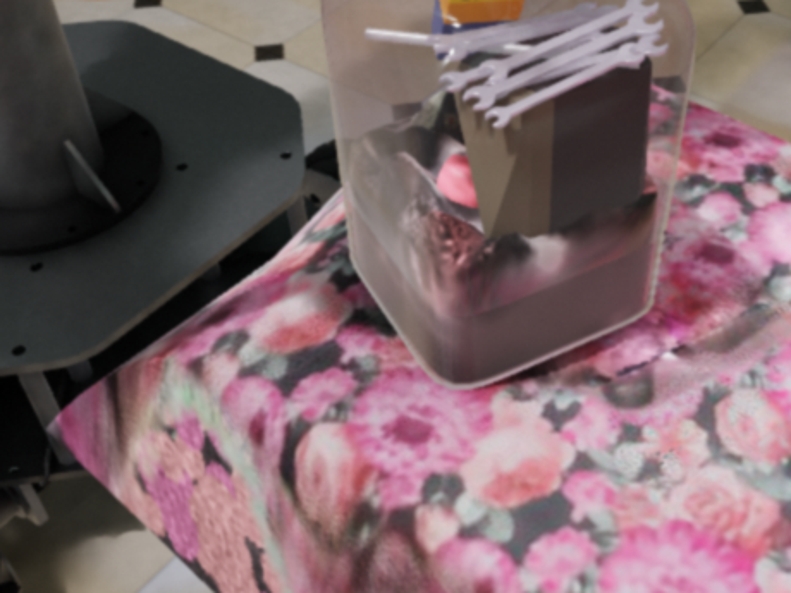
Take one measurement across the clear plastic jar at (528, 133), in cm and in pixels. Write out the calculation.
Physical size: about 16.9 cm
Edge pixels: (335, 133), (682, 133)
Size in pixels = 682 - 335 = 347 px
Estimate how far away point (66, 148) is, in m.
1.081
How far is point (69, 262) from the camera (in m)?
1.066
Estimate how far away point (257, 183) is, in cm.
115.0
